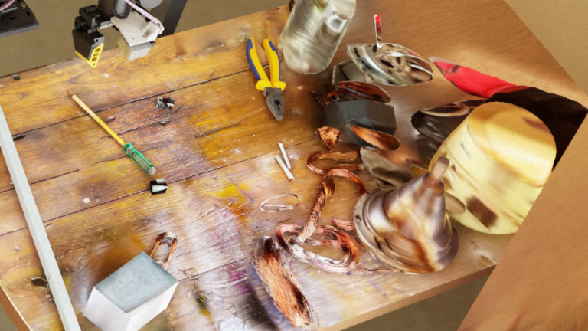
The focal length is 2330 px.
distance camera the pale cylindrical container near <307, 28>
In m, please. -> Approx. 4.37 meters
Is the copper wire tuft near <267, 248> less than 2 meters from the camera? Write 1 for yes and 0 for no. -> 0
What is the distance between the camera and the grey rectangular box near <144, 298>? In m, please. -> Approx. 3.84 meters
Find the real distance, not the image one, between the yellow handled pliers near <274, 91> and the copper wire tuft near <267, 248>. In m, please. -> Approx. 0.41 meters
